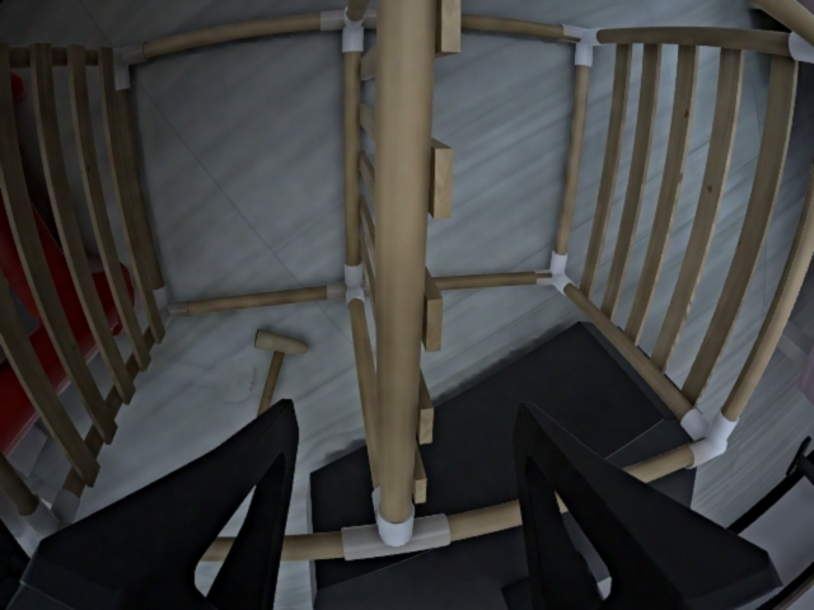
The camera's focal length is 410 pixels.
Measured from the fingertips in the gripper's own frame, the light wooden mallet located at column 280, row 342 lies 167 mm to the left, 211 mm down and 347 mm forward.
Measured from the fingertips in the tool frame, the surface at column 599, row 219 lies 227 mm to the right, 47 mm down and 366 mm forward.
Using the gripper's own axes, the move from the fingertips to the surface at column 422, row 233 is 5 mm to the right, 37 mm up and 45 mm forward.
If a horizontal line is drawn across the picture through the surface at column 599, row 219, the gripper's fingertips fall below it.
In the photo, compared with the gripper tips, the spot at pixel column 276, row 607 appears lower.
